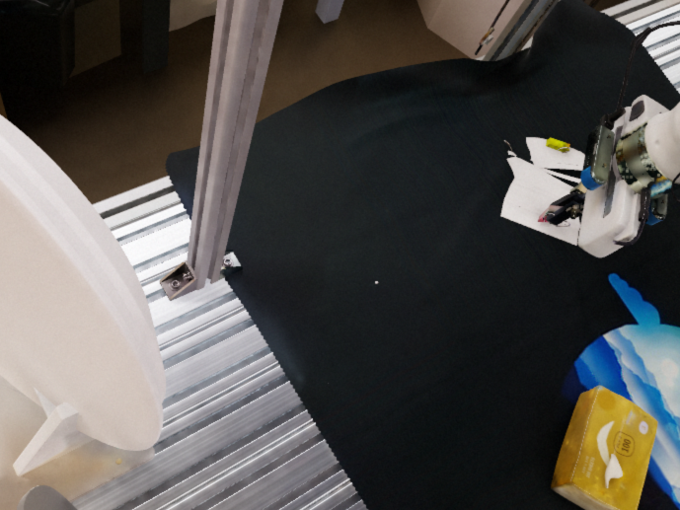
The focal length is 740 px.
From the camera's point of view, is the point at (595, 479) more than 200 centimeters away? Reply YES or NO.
NO
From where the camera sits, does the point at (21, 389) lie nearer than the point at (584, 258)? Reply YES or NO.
YES
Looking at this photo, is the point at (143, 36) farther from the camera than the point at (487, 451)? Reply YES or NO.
YES
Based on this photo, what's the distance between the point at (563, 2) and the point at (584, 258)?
45.2 centimeters
